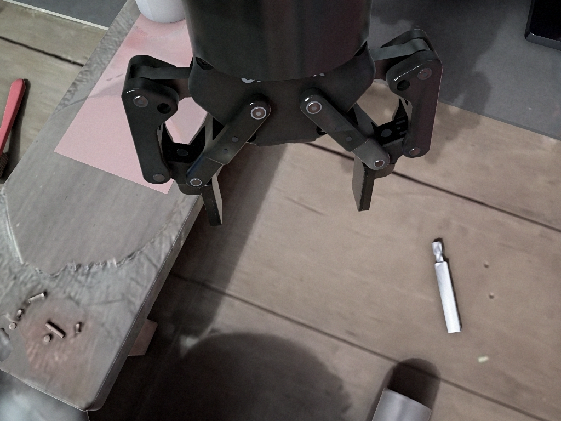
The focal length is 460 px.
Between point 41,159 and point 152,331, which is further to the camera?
point 152,331

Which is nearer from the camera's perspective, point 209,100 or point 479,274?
point 209,100

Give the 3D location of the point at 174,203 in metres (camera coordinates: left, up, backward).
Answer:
(0.085, 0.006, -0.369)

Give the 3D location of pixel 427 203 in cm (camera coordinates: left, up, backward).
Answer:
(-15.2, 0.8, -47.6)

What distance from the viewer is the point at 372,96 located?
20.22 inches

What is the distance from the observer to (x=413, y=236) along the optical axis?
1.528ft

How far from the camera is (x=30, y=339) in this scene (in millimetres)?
332

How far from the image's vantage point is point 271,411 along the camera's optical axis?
0.42m

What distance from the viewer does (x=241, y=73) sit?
170mm

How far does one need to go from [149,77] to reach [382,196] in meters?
0.32

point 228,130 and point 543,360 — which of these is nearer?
point 228,130

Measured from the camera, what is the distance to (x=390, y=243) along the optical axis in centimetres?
46.4

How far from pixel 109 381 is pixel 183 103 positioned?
23.0 cm

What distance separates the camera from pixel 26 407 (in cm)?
32.0

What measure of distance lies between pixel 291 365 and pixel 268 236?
126 millimetres

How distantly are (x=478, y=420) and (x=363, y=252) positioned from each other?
0.18m

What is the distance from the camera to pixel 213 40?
16.6 cm

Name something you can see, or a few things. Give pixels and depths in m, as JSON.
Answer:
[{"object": "small silver cylinder", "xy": [456, 324], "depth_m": 0.430}, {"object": "red handled brush", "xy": [18, 85], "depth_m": 0.515}]
